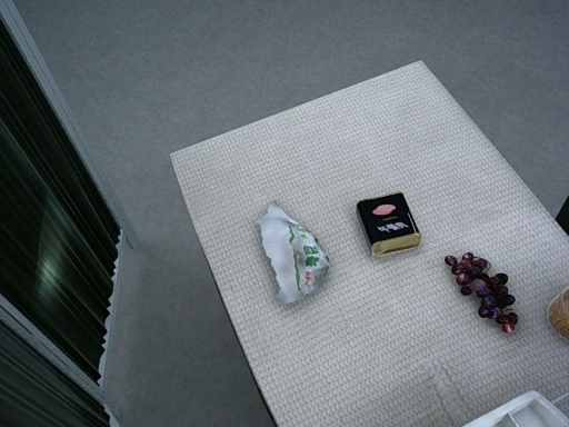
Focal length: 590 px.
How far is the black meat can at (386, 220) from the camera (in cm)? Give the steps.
True size: about 10.7 cm
Edges: (378, 195), (398, 252)
Apparent size = sqrt((398 - 378)^2 + (252 - 195)^2) = 60 px
Distance from the camera = focal length * true size / apparent size = 590 * 10.7 / 60 = 105.2 cm
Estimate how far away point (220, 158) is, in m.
1.21
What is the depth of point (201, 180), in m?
1.18
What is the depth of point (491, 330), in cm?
97.0
